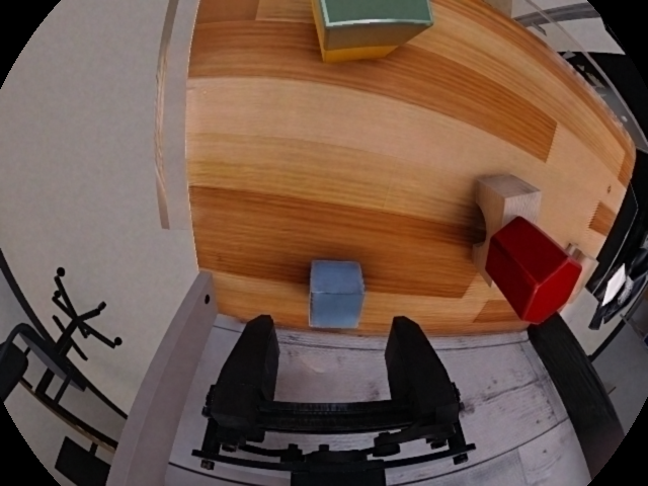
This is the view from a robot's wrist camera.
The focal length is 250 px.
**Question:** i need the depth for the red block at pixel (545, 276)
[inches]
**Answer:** 2.8 in.

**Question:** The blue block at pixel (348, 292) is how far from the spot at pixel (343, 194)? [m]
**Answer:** Just about 0.052 m.

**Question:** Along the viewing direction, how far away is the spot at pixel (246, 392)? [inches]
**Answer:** Somewhere near 2.8 in.

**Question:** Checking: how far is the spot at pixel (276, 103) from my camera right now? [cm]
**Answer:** Depth: 10.5 cm.

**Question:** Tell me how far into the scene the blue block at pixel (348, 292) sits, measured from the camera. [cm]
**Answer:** Estimated at 12.8 cm.

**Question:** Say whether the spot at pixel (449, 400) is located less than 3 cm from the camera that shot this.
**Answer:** nope

